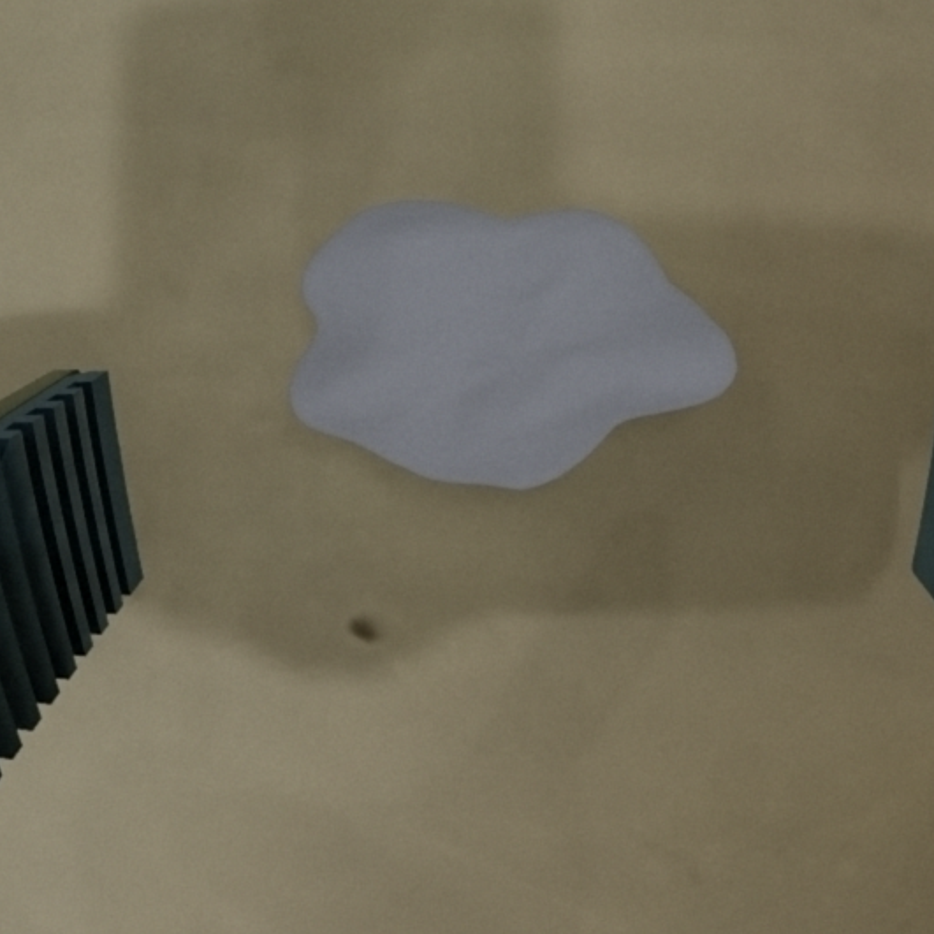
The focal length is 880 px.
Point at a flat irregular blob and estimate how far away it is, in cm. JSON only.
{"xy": [401, 301], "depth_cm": 12.1}
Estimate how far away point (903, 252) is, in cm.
13.9
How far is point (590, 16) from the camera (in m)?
0.134
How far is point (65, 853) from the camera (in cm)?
15.6
